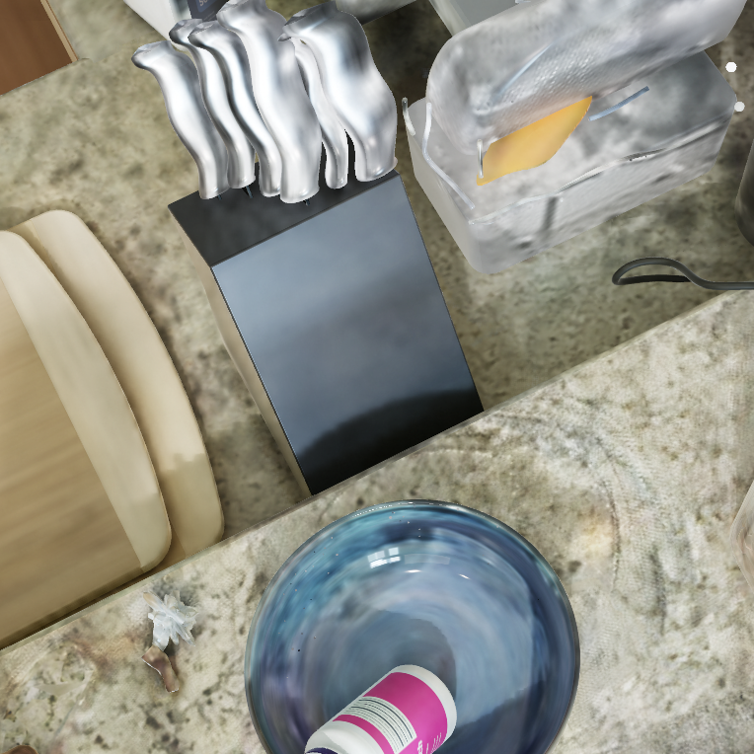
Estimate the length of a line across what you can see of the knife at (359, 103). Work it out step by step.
True size ≈ 11.3 cm
Endpoints: (311, 7), (392, 169)
Size in pixels = √((392 − 311)² + (169 − 7)²) = 181 px
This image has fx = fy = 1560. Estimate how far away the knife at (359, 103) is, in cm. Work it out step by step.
Distance = focal length × true size ÷ size in pixels = 1560 × 11.3 ÷ 181 = 97.4 cm
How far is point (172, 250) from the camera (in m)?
1.189
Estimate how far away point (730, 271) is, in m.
1.148
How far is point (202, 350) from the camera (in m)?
1.153
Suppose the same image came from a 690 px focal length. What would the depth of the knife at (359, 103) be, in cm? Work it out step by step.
Distance = focal length × true size ÷ size in pixels = 690 × 11.3 ÷ 181 = 43.1 cm
